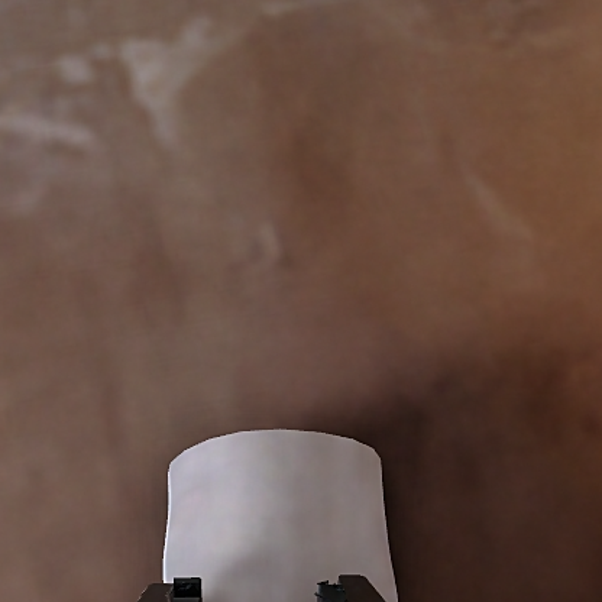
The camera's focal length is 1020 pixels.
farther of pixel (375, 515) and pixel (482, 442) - Pixel (482, 442).
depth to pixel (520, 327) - 5.9 inches.
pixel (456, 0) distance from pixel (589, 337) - 2.4 inches.
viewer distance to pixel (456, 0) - 6.8 inches.
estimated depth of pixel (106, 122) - 6.2 inches.
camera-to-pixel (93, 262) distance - 5.8 inches.
